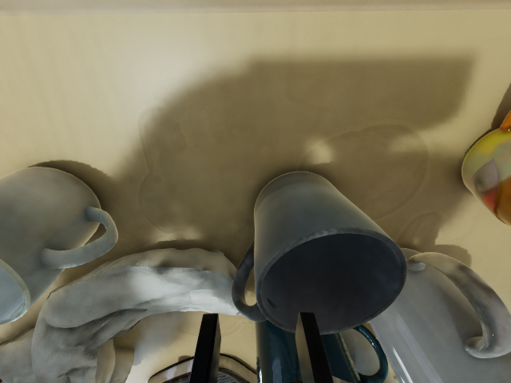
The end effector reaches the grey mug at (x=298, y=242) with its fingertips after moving 1.9 centimeters to the right, 3.4 centimeters up and 1.8 centimeters forward.
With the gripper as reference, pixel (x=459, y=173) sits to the right.
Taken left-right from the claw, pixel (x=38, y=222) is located 13.4 centimeters to the left.
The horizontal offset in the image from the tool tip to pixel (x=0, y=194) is 15.5 centimeters to the left.
